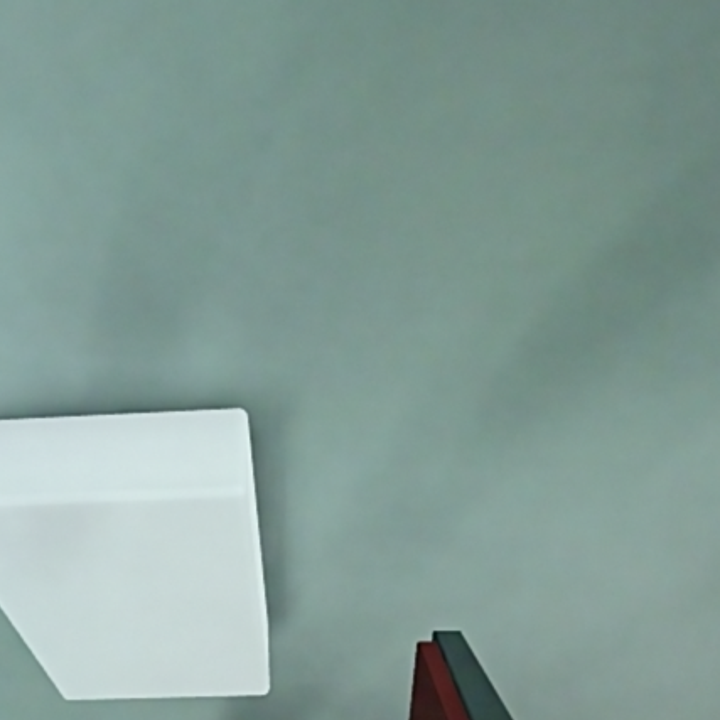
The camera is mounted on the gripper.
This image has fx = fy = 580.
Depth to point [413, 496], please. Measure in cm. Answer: Approximately 16.2 centimeters
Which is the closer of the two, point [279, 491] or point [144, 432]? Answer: Point [144, 432]
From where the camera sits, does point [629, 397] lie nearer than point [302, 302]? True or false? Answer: False
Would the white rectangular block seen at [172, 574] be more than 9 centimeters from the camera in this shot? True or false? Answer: True
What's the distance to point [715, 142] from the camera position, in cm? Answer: Approximately 10.8 centimeters
